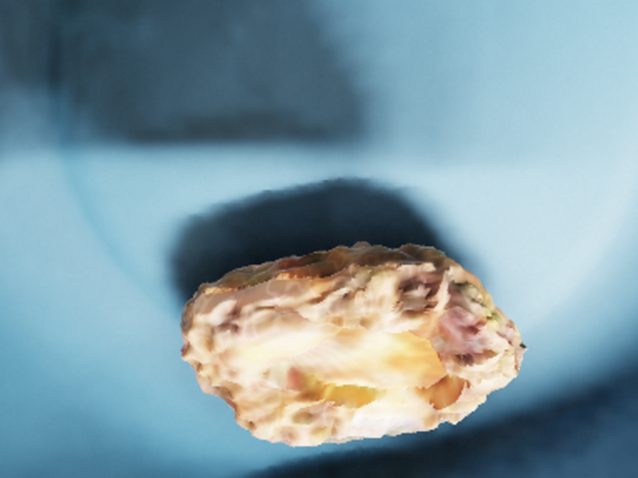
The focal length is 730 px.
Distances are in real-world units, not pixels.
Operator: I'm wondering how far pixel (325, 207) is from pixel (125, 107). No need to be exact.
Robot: roughly 2 in
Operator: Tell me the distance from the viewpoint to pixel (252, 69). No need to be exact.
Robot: roughly 6 in
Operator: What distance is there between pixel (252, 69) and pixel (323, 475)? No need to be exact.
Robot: roughly 4 in
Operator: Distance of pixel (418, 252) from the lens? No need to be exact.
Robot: roughly 5 in
